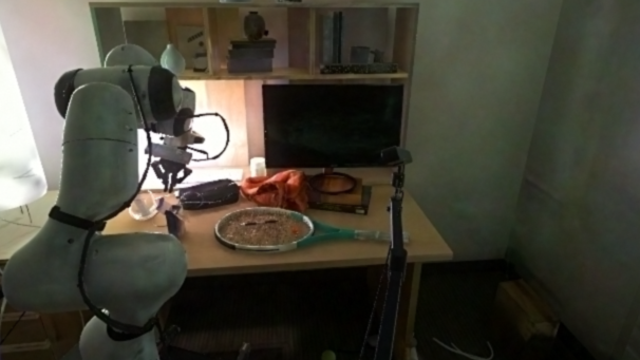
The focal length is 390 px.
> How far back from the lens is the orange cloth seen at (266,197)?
about 5.0 ft
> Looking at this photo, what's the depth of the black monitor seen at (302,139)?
about 4.9 ft
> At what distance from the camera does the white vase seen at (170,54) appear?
about 5.0 ft
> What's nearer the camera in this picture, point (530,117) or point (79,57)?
point (79,57)
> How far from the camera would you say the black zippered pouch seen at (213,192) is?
about 5.2 ft
